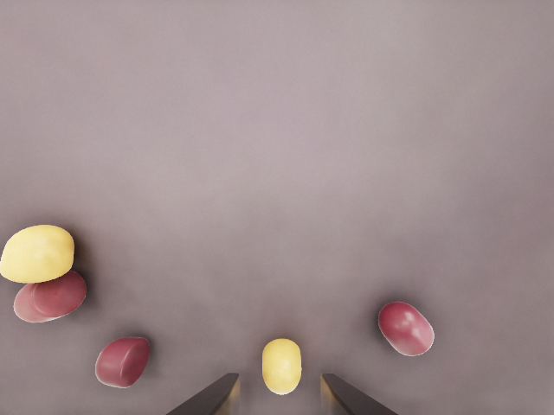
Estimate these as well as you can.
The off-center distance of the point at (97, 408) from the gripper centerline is 71 millimeters left.
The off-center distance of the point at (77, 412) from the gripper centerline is 79 millimeters left.
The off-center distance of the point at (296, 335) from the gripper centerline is 6 millimeters right.
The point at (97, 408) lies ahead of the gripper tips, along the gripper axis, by 17 millimeters.
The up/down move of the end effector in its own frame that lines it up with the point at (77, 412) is 24 millimeters down.
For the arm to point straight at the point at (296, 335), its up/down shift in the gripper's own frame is 12 millimeters up.
